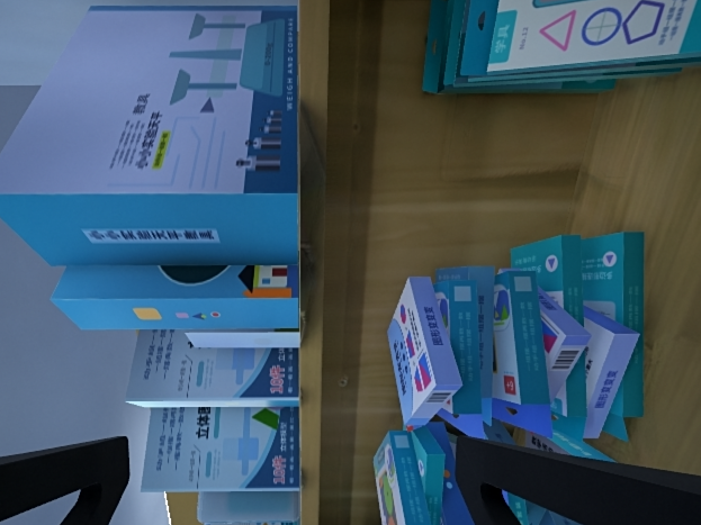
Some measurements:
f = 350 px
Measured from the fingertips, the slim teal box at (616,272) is 37.6 centimeters away.
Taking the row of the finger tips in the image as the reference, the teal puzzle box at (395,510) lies below it.
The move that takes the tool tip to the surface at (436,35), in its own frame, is 13.5 centimeters right, 28.0 centimeters up and 26.1 centimeters forward.
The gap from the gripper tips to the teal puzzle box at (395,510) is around 34.9 centimeters.
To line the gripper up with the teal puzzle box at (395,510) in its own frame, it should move 10.7 centimeters right and 21.3 centimeters down.
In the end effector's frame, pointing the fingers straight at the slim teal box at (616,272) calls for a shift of 29.8 centimeters right and 4.9 centimeters up.
